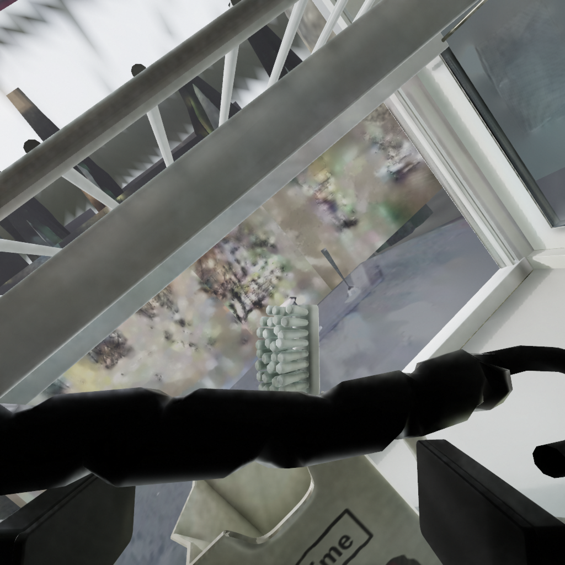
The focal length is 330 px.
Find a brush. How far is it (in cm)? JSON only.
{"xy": [286, 364], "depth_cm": 18.5}
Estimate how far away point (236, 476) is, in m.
0.264
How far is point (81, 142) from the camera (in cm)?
6.2
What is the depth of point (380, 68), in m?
0.134
